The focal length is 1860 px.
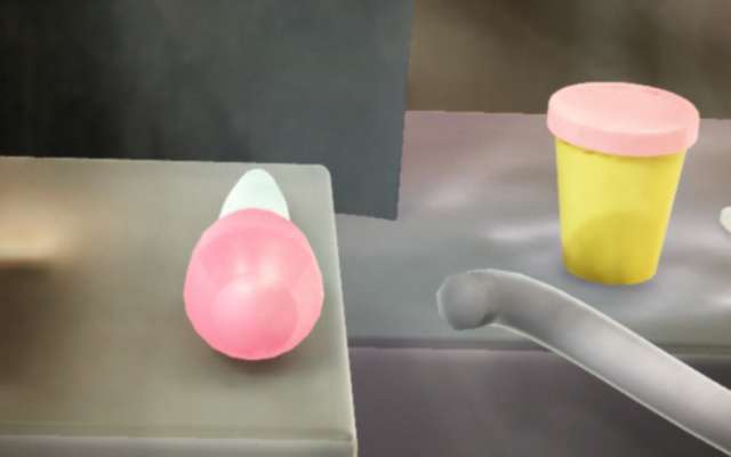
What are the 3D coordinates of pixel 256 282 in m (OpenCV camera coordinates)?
(-0.025, 0.013, 0.430)

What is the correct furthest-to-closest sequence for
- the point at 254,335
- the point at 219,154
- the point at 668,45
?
the point at 668,45 > the point at 219,154 > the point at 254,335

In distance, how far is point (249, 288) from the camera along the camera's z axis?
0.430 m

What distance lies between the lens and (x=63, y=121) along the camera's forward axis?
0.680 m

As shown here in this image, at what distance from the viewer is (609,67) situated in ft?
2.958

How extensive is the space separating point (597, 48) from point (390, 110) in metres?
0.234

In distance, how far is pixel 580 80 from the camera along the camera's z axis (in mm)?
905

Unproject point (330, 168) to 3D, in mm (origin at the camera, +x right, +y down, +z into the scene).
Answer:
(-13, -23, 702)

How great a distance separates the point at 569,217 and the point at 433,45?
0.250 m

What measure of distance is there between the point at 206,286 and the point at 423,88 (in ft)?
1.550

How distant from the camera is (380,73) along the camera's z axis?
0.685 metres

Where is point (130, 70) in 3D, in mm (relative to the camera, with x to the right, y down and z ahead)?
(-84, -57, 670)

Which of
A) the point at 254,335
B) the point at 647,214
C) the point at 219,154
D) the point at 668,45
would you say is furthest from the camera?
the point at 668,45

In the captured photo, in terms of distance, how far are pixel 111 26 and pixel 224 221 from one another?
226 millimetres

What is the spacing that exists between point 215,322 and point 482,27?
19.00 inches

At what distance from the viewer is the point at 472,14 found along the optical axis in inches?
35.03

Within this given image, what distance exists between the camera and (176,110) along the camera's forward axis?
0.681 meters

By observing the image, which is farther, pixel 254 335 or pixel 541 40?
pixel 541 40

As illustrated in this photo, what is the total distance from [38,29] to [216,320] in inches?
10.30

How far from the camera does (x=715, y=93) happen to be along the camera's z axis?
2.961ft

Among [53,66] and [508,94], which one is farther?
[508,94]

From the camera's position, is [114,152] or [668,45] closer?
[114,152]

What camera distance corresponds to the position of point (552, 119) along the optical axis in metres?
0.649
